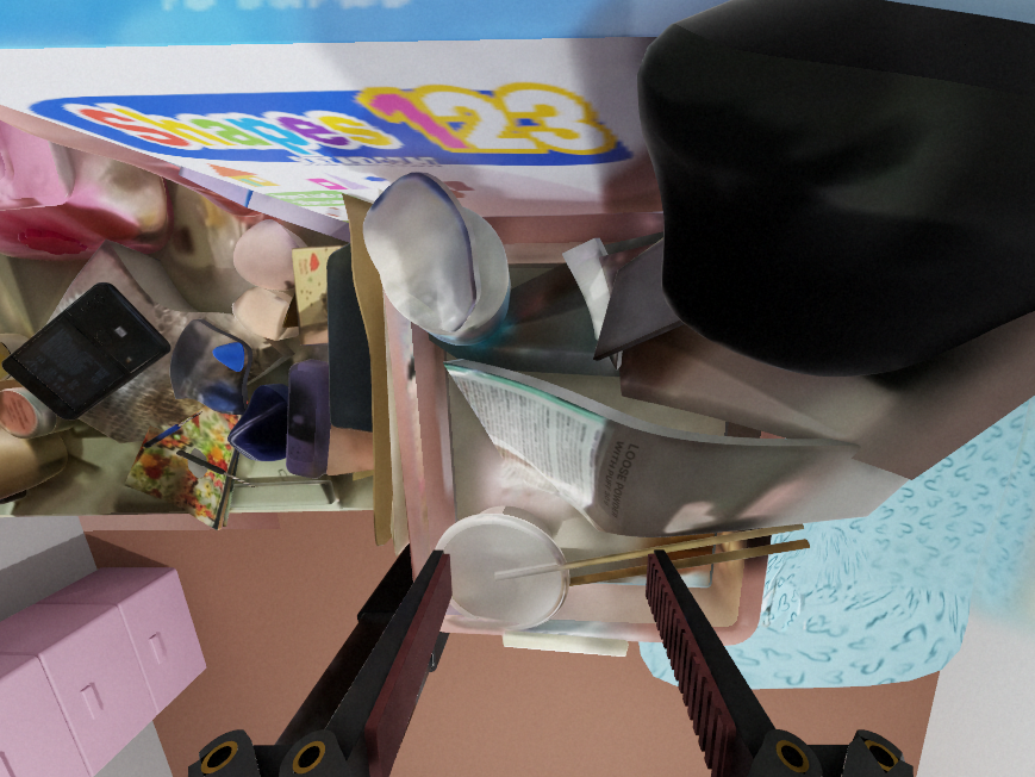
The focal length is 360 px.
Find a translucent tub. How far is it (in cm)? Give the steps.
Pixel: (527, 597)
Edge pixels: (487, 508), (521, 629)
Span in pixels = sqrt((521 - 487)^2 + (629 - 508)^2) = 126 px
True span: about 7.8 cm
Depth = focal length * true span / span in pixels = 360 * 7.8 / 126 = 22.3 cm
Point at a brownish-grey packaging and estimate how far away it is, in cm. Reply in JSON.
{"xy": [916, 401], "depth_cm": 12.3}
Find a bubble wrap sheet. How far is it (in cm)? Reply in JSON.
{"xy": [126, 416], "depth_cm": 34.9}
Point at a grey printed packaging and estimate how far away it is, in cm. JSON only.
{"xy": [754, 483], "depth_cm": 15.5}
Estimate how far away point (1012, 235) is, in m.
0.070
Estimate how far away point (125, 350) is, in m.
0.310
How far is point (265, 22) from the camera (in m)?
0.080
